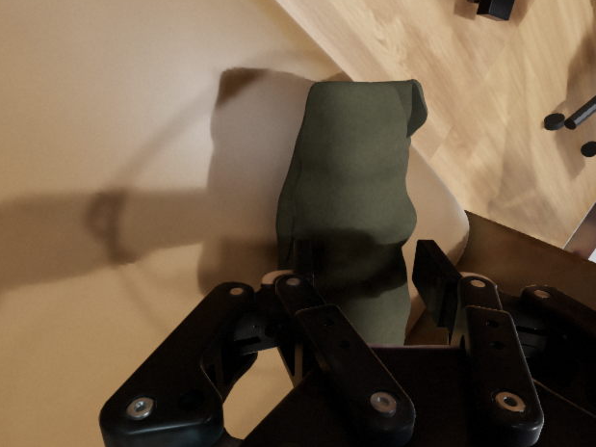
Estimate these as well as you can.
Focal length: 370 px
Pixel 495,95 lies at roughly 1.02 meters from the camera.
For pixel 407,407 versus pixel 424,297, the deeper object is pixel 424,297.
Taking depth into account, pixel 3,80 and pixel 77,433 are 0.19 meters apart.
Pixel 3,80 sits 0.15 meters from the camera.
The depth of pixel 404,376 is 0.09 meters.
The additional distance from the camera to pixel 413,136, beyond pixel 77,433, is 0.70 meters.
The actual distance between pixel 424,297 and pixel 413,136 is close to 0.83 meters.
